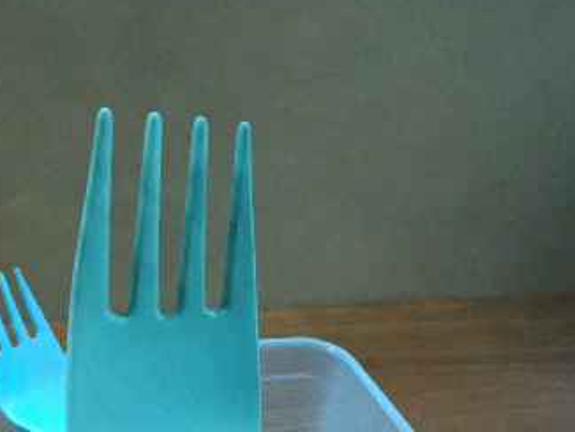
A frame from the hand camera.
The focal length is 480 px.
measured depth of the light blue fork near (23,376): 14.7 cm.
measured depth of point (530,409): 32.5 cm.
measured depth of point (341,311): 44.2 cm.
